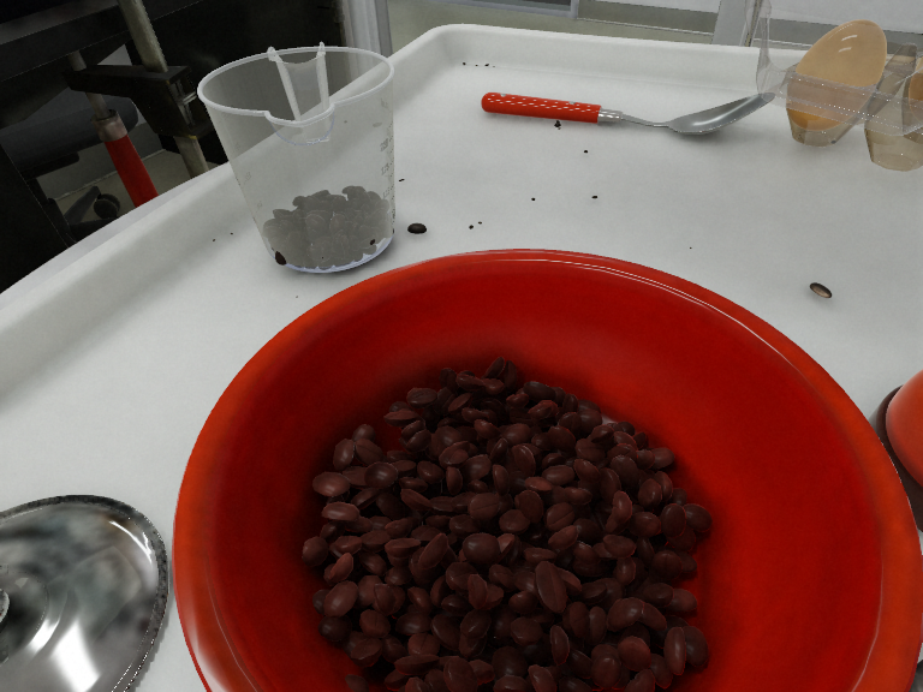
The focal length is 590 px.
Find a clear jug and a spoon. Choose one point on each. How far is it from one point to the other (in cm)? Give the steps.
Clear jug: at (309, 209), depth ≈ 26.0 cm
Spoon: at (507, 103), depth ≈ 42.3 cm
Gap in the image plane ≈ 15.0 cm
Depth gap = 42.3 - 26.0 = 16.3 cm
Straight-line distance = √(gap in the image plane² + depth gap²) = √(15.0² + 16.3²) = 22.2 cm
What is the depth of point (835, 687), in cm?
10.2
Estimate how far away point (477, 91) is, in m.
0.470
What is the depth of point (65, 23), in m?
0.358
